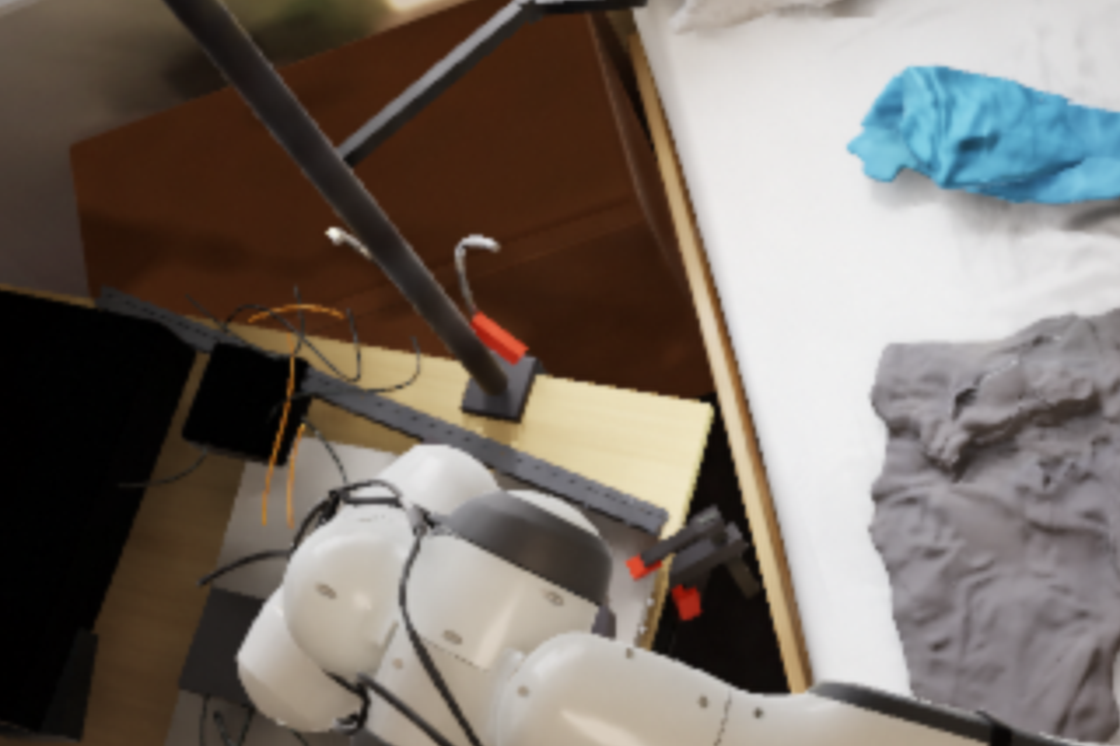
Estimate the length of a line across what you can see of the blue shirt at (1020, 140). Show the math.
Real span: about 12.1 cm
Edges: (1011, 202), (1029, 88)
Span in the image = sqrt((1029 - 1011)^2 + (202 - 88)^2) = 115 px
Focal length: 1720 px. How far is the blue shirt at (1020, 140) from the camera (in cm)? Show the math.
Distance = focal length * real span / span in the image = 1720 * 12.1 / 115 = 181.0 cm
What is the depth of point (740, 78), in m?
1.980
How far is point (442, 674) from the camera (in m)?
1.005
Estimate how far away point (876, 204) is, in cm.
188.3
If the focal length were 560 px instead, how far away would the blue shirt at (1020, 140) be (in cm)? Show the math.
Distance = focal length * real span / span in the image = 560 * 12.1 / 115 = 58.9 cm
